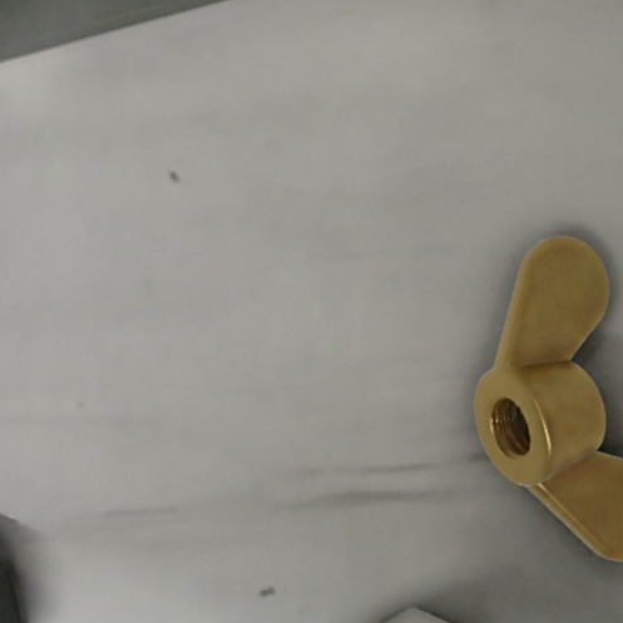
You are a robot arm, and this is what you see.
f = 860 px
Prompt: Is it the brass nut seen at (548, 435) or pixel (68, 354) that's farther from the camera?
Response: pixel (68, 354)

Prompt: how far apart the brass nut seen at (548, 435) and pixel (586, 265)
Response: about 1 in

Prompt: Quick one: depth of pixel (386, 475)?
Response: about 5 in

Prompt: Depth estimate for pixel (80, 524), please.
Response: about 6 in

